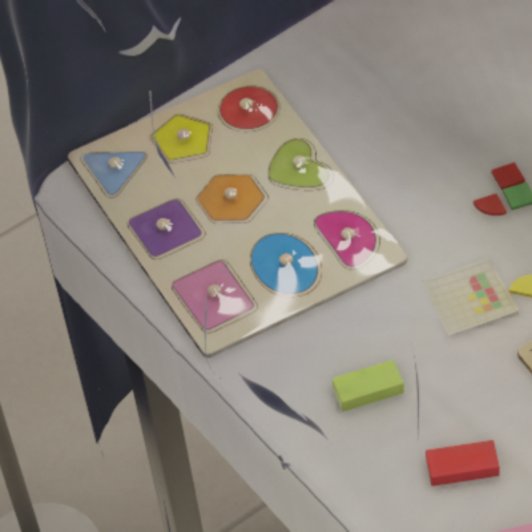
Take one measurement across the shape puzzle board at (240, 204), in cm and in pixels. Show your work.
True size ≈ 21.9 cm
Opposite edges: (145, 272), (324, 147)
Size in the image = sqrt((324 - 145)^2 + (272 - 147)^2) = 218 px
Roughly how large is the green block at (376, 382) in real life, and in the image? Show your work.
True size ≈ 6.0 cm
Opposite edges: (335, 395), (400, 375)
Size in the image = sqrt((400 - 335)^2 + (395 - 375)^2) = 68 px
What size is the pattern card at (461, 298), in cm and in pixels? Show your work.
True size ≈ 6.7 cm
Opposite edges: (435, 308), (502, 284)
Size in the image = sqrt((502 - 435)^2 + (308 - 284)^2) = 71 px
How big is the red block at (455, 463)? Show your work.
True size ≈ 6.0 cm
Opposite edges: (428, 468), (497, 457)
Size in the image = sqrt((497 - 428)^2 + (468 - 457)^2) = 70 px
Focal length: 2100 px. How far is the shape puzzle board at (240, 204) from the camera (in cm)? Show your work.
Distance from the camera = focal length * true size / size in the image = 2100 * 21.9 / 218 = 211.0 cm
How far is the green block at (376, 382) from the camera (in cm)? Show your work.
Distance from the camera = focal length * true size / size in the image = 2100 * 6.0 / 68 = 185.3 cm
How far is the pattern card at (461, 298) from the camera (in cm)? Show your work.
Distance from the camera = focal length * true size / size in the image = 2100 * 6.7 / 71 = 198.2 cm
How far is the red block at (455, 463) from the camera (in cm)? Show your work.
Distance from the camera = focal length * true size / size in the image = 2100 * 6.0 / 70 = 180.0 cm
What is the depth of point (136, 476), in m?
2.69
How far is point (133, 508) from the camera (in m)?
2.67
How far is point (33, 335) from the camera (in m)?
2.84
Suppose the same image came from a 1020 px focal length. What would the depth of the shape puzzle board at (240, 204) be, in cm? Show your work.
Distance from the camera = focal length * true size / size in the image = 1020 * 21.9 / 218 = 102.5 cm
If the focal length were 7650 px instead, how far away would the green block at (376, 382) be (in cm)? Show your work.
Distance from the camera = focal length * true size / size in the image = 7650 * 6.0 / 68 = 675.0 cm
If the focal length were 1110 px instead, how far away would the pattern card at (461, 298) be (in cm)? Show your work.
Distance from the camera = focal length * true size / size in the image = 1110 * 6.7 / 71 = 104.7 cm
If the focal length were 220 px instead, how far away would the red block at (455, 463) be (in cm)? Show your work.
Distance from the camera = focal length * true size / size in the image = 220 * 6.0 / 70 = 18.9 cm
